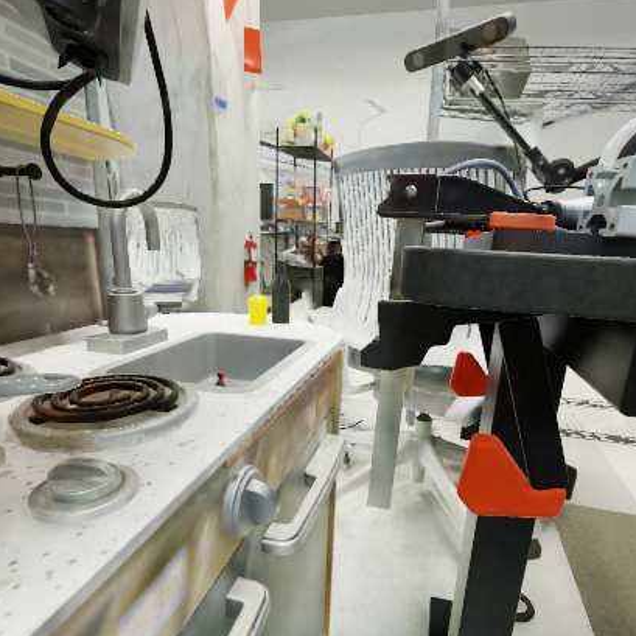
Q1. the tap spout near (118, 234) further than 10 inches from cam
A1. Yep.

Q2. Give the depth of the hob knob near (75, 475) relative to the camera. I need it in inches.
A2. 9.1

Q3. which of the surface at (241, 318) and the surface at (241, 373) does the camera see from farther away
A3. surface at (241, 318)

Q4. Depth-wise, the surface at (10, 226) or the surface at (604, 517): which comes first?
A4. surface at (10, 226)

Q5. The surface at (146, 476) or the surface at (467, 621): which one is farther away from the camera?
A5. surface at (467, 621)

